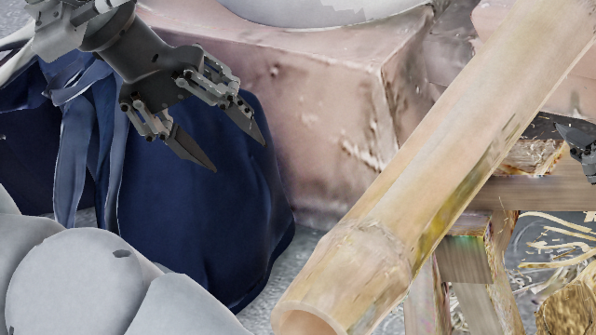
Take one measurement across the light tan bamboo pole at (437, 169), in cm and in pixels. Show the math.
True size ≈ 7.7 cm
Edge pixels: (403, 144), (474, 196)
Apparent size = √((474 - 403)² + (196 - 144)²) = 88 px
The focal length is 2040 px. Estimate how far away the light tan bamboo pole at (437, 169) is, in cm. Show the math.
Depth = focal length × true size / apparent size = 2040 × 7.7 / 88 = 178.5 cm
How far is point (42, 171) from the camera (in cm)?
264.1
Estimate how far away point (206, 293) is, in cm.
132.7
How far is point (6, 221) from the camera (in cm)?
138.6
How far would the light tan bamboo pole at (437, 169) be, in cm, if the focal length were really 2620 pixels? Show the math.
Depth = focal length × true size / apparent size = 2620 × 7.7 / 88 = 229.2 cm
